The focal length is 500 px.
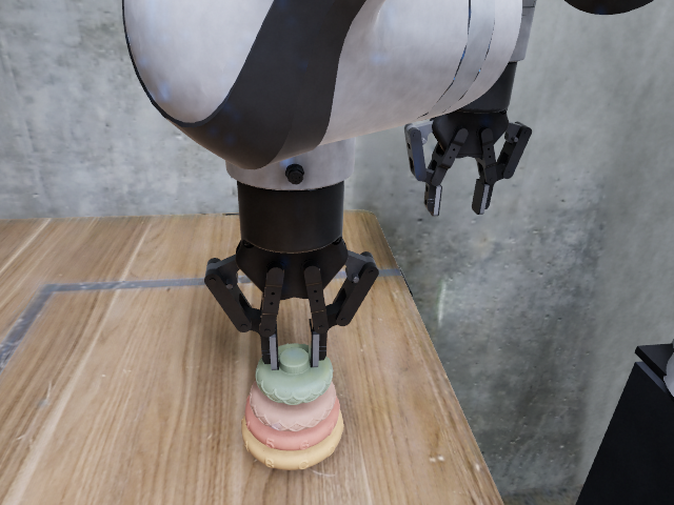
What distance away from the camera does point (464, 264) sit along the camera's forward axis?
1.01m

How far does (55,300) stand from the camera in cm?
64.0

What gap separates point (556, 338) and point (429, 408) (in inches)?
29.99

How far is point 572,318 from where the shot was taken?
3.652ft

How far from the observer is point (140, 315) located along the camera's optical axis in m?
0.62

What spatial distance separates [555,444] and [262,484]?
3.770ft

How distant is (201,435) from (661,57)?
939 mm

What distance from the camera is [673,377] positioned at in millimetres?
525

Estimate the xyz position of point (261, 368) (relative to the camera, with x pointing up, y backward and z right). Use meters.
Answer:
(-0.099, -0.422, -0.064)

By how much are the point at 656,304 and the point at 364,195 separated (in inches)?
29.10

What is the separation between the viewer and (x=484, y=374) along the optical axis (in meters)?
1.16

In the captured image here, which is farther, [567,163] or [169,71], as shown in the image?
[567,163]

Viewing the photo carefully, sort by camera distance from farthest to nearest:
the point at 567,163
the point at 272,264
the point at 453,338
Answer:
the point at 453,338
the point at 567,163
the point at 272,264

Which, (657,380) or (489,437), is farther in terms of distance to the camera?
(489,437)

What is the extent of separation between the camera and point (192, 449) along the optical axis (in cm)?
44.5

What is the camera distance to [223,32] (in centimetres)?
14.6

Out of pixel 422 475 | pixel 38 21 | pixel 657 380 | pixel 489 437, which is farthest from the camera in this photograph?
pixel 489 437

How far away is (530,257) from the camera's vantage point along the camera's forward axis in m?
1.02

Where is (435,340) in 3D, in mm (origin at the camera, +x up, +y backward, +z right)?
(-194, -1097, 218)

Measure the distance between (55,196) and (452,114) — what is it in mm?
689

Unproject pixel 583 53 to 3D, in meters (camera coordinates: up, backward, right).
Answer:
(0.336, -0.836, 0.416)

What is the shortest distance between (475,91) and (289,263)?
0.608 ft

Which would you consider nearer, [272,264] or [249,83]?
[249,83]
